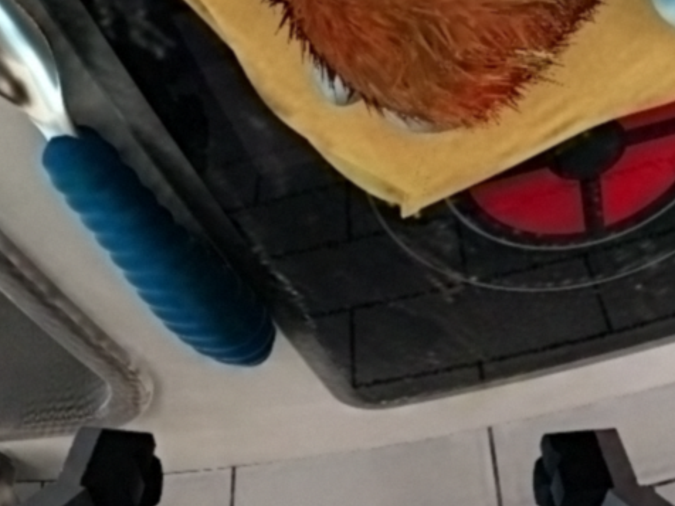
how far away is the spot at (x=321, y=272) from the blue handled metal utensil @ (x=186, y=275)
In millimetres, please. Reply in plain English.
33 mm

Estimate how far from the lens the spot at (x=321, y=272) is. In millimetres, please. Reply in plain English.
Maybe 158 mm.

how much farther is the blue handled metal utensil @ (x=186, y=275) compared to the spot at (x=173, y=14)
In millimetres, please. Reply in plain English.
By about 33 mm.

I need the actual distance from the spot at (x=236, y=200) to the spot at (x=78, y=339), not the on-screen one. In millimetres, please. Reply in plain English.
That's roughly 74 mm.

I need the actual distance from the spot at (x=98, y=372) to the spot at (x=173, y=14), not the on-screen one. In millimetres, please. Reply in plain English.
roughly 125 mm

How much distance separates the camera from the spot at (x=78, y=339) in millimetres? Reply in plain English.
Somewhere near 181 mm.

Can you tell how far the spot at (x=423, y=146) is from the camera in millimetres? Reply in plain English.
The camera is 120 mm from the spot at (x=423, y=146).

